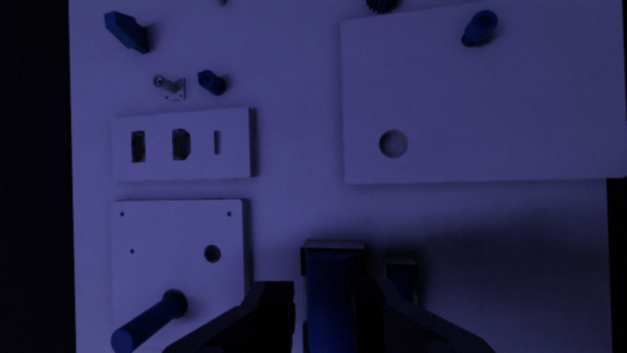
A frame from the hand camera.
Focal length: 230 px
Which way, up or down in its own camera frame, should the end effector shift to point directly at the round blue connector at (218, 85)?
Answer:
up
Which way, up or down in its own camera frame, should the end effector shift to point directly at the small blue stepped cylinder at (475, 30)?
Answer:
up
Which way, up or down in its own camera frame, should the end effector shift to point directly at the flat blue plug at (122, 21)?
Answer:
up
Which way, up or down in its own camera frame, should the end effector shift to point directly at the blue rod at (131, 333)?
Answer:
down
